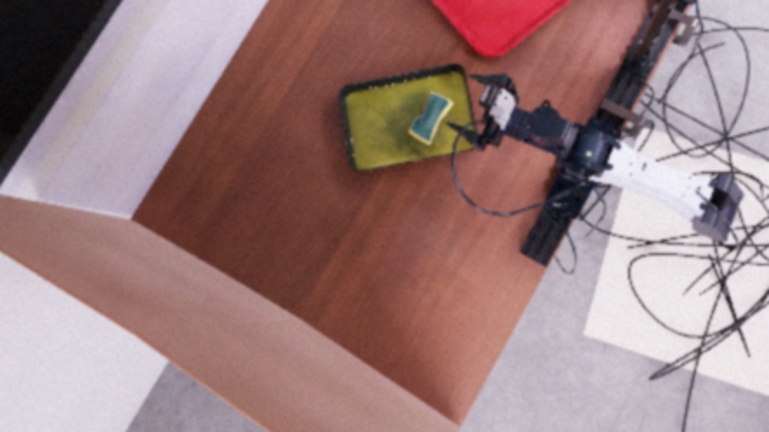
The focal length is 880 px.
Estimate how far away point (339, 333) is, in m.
1.75
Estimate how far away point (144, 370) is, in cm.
239.4
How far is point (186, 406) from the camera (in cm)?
248.7
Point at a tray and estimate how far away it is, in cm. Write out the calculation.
Location: (377, 106)
Opposite edges: (343, 130), (471, 105)
Size in pixels = √((471 - 343)² + (130 - 105)²) = 130 px
Real size ≈ 27.0 cm
Depth = focal length × real size / size in pixels = 880 × 27.0 / 130 = 182.8 cm
